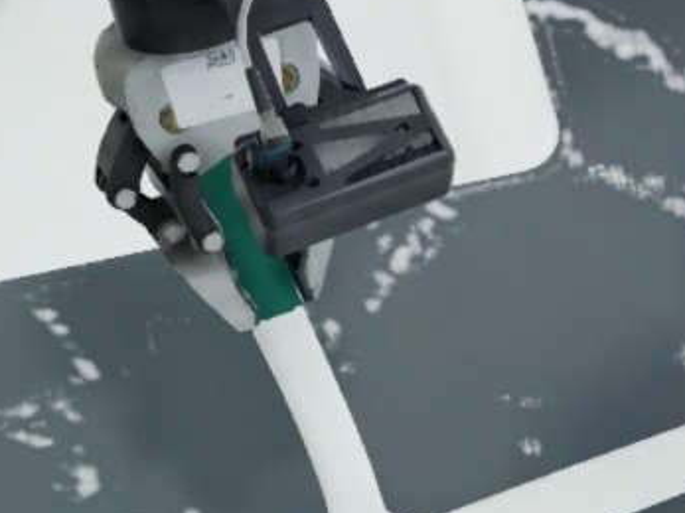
Find the depth of the point at (348, 24). (Unit: meters)
Answer:
1.63
Where along the depth axis is the point at (445, 146), counting from the camera (meters)?
Answer:
1.18
What depth would a depth sensor at the camera report for the point at (178, 85) (meters)?
Answer:
1.25
Measure how far the point at (178, 85) and the point at (348, 24) are from each other. (Unit: meters)
Answer:
0.39
So how far away from us is the point at (528, 34) in this picture (meters)?
Answer:
1.46
How far back from the lens is the point at (180, 89) (meters)?
Answer:
1.25
